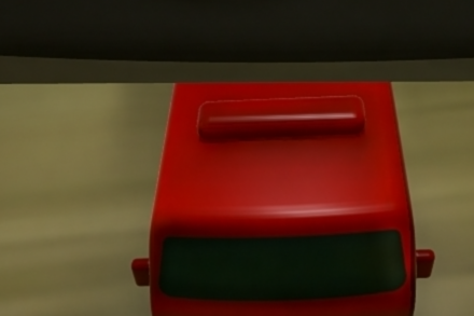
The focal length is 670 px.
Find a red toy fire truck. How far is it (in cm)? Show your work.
Location: (311, 169)
Edges: (148, 244), (415, 244)
Apparent span = 415 - 148 = 267 px
Physical span ≈ 3.8 cm
Distance from the camera = focal length · physical span / apparent span = 670 · 3.8 / 267 = 9.5 cm
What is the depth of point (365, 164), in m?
0.100
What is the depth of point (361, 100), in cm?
10.6
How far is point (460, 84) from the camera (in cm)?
18.0
